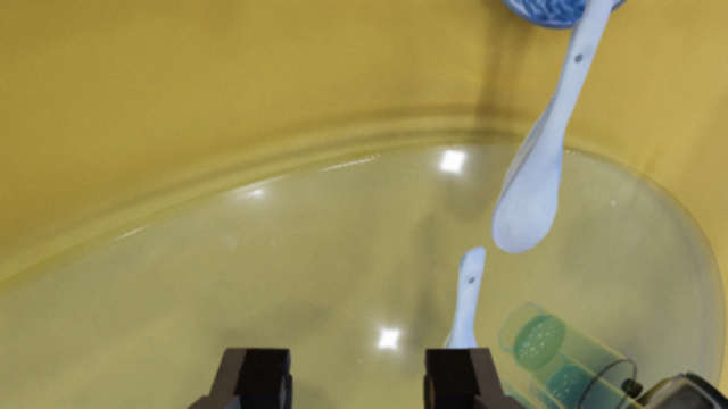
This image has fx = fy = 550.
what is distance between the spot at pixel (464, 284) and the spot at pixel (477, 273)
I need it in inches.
0.4 inches
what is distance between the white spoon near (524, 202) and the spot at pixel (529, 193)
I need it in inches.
0.2 inches
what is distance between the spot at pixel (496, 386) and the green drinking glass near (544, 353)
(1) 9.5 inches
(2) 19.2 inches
1
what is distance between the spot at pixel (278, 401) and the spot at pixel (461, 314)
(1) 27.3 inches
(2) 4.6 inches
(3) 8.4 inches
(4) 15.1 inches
3
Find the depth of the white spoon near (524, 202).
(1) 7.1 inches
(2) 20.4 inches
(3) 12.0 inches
3
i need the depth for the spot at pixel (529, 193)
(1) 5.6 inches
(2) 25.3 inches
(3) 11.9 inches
3
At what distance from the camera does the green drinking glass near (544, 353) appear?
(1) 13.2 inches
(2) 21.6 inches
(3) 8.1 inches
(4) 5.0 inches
1
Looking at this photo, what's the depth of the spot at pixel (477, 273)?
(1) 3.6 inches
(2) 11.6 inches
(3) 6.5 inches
2
